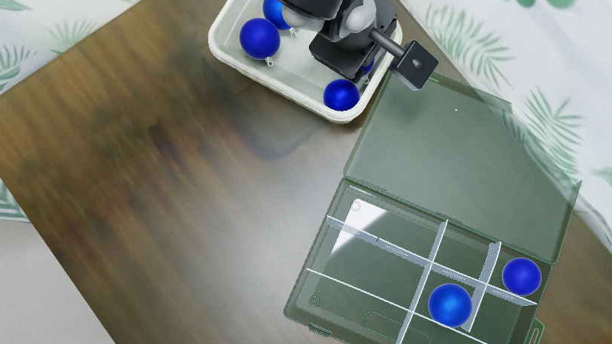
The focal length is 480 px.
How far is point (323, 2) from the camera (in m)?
0.40
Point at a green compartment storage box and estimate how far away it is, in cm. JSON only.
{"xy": [367, 271], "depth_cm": 65.0}
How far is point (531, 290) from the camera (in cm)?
61.1
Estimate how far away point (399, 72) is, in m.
0.55
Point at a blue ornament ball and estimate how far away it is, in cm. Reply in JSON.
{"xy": [262, 42], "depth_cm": 63.9}
